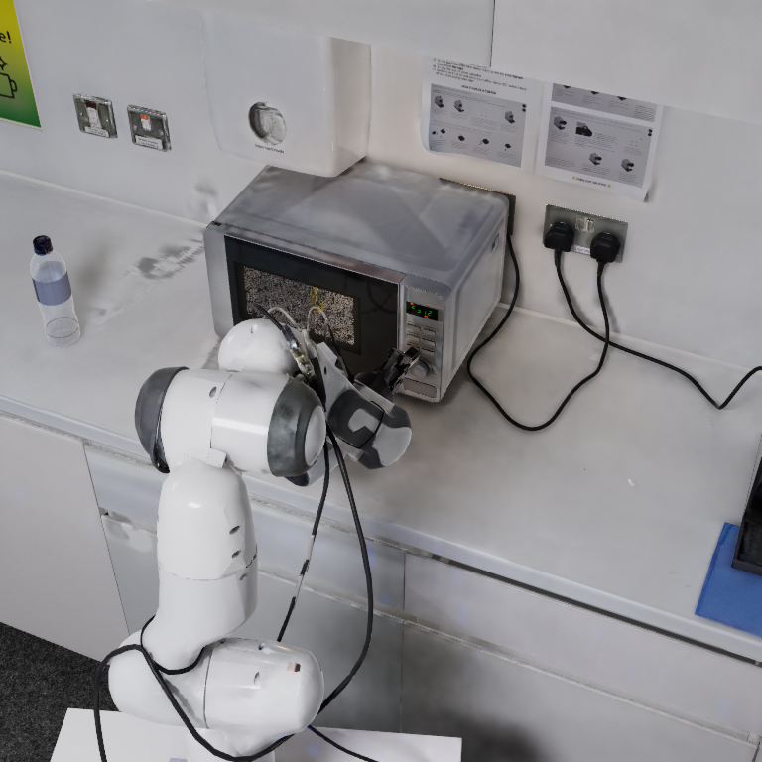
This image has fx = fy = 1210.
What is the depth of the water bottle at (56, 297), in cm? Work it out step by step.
True span ≈ 5.9 cm
Edge pixels: (38, 302), (72, 294)
Apparent span = √((72 - 38)² + (302 - 294)²) = 35 px
Distance from the camera = focal length · true span / apparent span = 1210 · 5.9 / 35 = 204.0 cm
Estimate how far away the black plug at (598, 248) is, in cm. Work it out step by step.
True span ≈ 5.2 cm
Edge pixels: (591, 241), (613, 261)
Apparent span = √((613 - 591)² + (261 - 241)²) = 30 px
Distance from the camera = focal length · true span / apparent span = 1210 · 5.2 / 30 = 209.7 cm
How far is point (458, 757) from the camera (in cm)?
174.5
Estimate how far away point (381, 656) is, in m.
2.144
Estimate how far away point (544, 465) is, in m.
1.975
